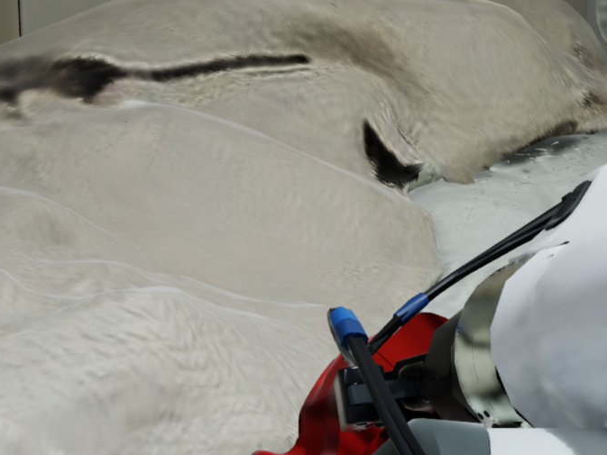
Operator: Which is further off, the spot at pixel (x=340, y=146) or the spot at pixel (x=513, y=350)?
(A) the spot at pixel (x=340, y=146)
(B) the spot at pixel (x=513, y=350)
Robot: A
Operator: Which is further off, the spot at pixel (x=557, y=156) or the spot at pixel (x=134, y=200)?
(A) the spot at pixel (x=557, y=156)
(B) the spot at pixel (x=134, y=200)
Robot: A
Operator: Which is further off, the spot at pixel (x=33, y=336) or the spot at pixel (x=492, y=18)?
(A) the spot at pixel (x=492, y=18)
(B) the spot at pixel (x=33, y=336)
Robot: A
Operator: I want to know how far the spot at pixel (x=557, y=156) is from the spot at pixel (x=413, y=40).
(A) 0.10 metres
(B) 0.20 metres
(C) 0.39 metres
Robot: B
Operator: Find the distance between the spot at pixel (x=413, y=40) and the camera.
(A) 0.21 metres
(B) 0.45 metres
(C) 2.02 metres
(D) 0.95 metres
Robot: C
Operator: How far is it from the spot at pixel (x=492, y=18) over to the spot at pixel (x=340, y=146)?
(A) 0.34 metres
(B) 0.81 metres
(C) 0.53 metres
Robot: A
